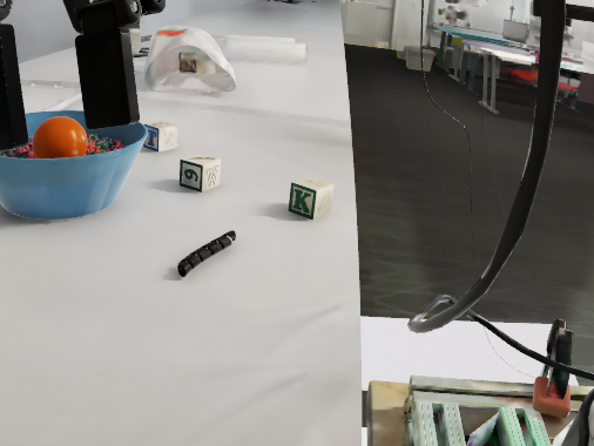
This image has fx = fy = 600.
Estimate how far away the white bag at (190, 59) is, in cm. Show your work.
Real size ≈ 15.0 cm
Edges: (145, 59), (226, 59)
Apparent size = 226 − 145 = 81 px
Distance from the camera = focal length × real size ÷ apparent size = 600 × 15.0 ÷ 81 = 111.1 cm
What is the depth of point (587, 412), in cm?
21.7
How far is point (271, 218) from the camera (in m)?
0.554
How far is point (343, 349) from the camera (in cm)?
36.9
